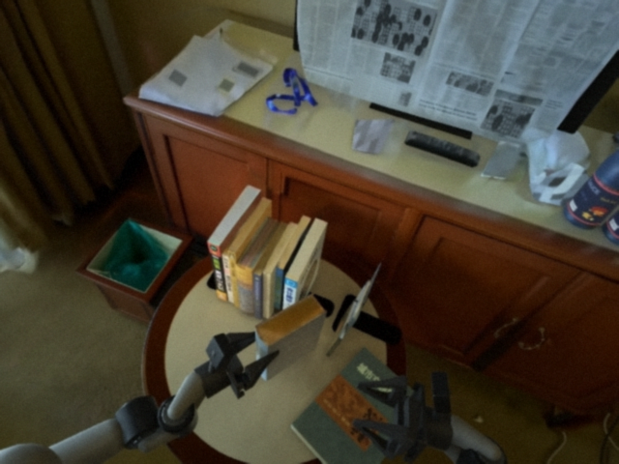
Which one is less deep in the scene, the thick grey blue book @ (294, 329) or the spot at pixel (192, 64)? the thick grey blue book @ (294, 329)
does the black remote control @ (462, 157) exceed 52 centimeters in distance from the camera yes
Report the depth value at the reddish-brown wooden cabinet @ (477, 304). 103.6 centimeters
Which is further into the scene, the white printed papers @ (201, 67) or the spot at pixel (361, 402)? the white printed papers @ (201, 67)
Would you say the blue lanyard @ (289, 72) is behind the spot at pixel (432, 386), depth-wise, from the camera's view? yes
